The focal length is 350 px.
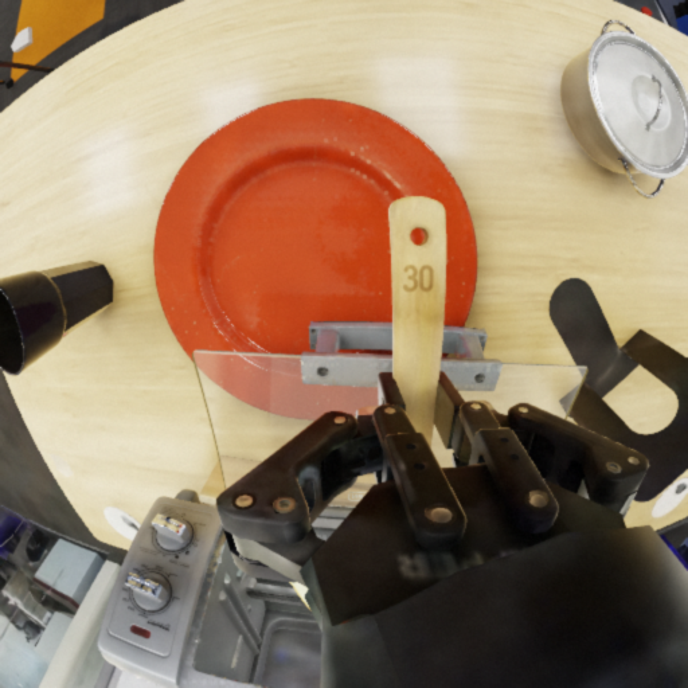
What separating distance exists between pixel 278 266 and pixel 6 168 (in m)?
0.398

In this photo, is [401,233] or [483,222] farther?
[483,222]

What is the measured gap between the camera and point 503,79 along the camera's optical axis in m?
0.197

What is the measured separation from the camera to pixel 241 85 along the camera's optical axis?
0.215m

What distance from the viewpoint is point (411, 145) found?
0.683 feet

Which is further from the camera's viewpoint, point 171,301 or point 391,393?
point 171,301

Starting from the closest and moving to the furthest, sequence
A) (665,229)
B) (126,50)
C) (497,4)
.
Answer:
1. (497,4)
2. (126,50)
3. (665,229)

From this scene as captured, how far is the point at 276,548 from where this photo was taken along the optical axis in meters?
0.073

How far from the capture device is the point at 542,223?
239mm

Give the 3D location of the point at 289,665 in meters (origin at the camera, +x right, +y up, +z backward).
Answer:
(-0.069, -0.410, -0.301)

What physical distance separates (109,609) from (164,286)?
0.929 feet

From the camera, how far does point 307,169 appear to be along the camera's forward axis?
23.9 centimetres

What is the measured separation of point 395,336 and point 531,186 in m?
0.194

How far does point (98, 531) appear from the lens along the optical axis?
1.579 feet

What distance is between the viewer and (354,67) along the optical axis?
205 mm

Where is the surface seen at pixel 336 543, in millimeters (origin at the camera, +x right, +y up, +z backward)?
(-2, -45, -69)

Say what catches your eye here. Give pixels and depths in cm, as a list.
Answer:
- wooden spatula (417, 335): 14.8 cm
- black cup (67, 296): 22.3 cm
- steel pot lid (649, 98): 14.0 cm

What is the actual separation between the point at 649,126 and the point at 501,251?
0.544 feet
